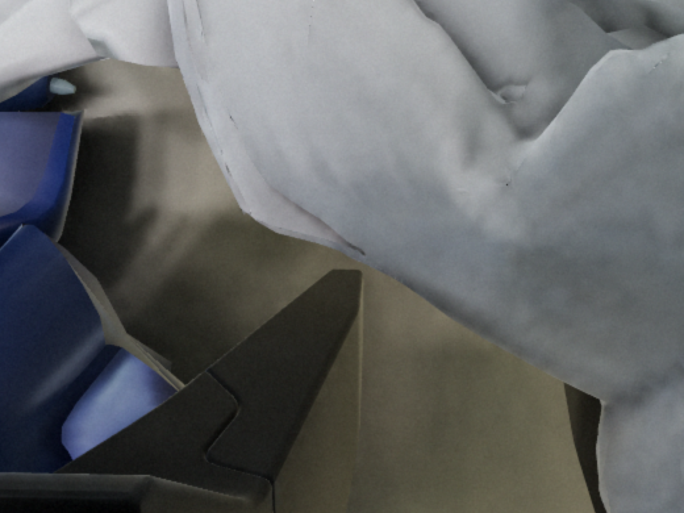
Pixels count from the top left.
distance camera the spot at pixel (233, 362)
Use centimetres.
=> ~7.9cm
farther from camera: the spot at pixel (84, 158) than the spot at pixel (146, 459)?
=> Yes
For this image, determine the depth of the spot at pixel (46, 73). Use centimetres.
=> ~6.9cm
How far off is the spot at pixel (233, 362) from the spot at pixel (222, 74) in centimetres?
=> ~3.0cm
From the camera, how far is the spot at pixel (424, 438) in centimetres?
=> ~15.7cm
